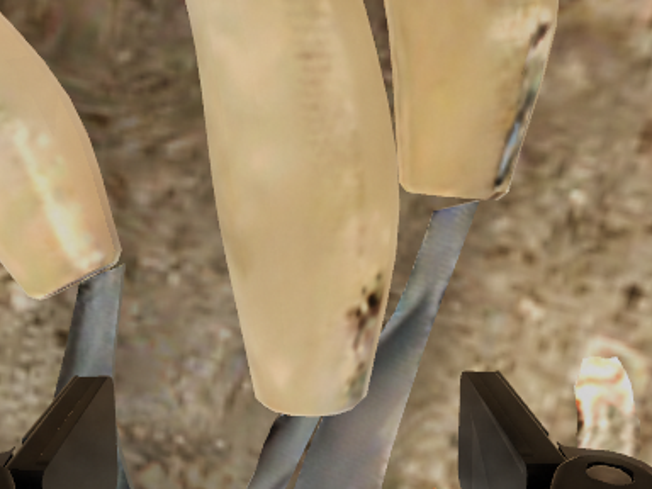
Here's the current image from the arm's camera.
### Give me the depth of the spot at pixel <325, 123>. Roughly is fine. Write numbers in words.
sixteen centimetres

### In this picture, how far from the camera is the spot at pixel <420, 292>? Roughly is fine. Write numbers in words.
twenty centimetres

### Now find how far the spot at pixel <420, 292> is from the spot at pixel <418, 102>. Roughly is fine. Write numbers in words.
five centimetres

